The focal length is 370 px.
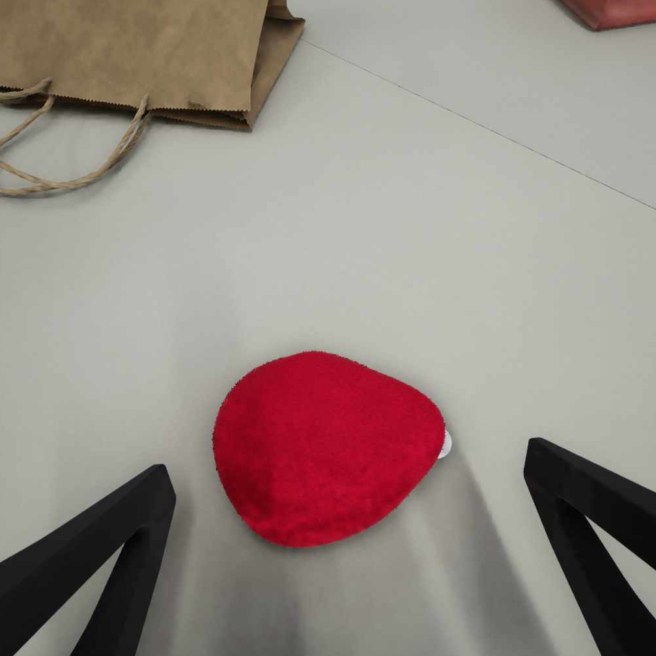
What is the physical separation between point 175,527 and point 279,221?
0.495 ft

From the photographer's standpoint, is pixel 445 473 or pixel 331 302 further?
pixel 331 302

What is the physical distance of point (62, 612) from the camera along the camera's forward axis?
12.2cm

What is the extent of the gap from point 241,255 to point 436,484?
14.1 centimetres

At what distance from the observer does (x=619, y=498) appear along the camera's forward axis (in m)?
0.07

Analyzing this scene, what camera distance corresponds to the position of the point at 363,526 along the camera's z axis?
0.364ft

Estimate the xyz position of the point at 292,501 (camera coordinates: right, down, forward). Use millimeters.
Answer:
(-10, 49, 104)

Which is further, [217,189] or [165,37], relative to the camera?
[165,37]

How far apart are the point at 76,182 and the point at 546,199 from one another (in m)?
0.26

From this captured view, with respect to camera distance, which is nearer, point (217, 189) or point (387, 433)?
point (387, 433)

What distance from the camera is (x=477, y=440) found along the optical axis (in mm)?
141

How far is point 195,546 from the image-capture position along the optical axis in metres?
0.13

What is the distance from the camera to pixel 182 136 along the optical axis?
9.86 inches

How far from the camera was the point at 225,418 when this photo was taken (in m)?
0.12

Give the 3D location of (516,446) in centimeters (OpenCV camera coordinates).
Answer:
(7.1, 4.4, 13.9)

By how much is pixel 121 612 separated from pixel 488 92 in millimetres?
324

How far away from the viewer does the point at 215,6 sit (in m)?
0.24
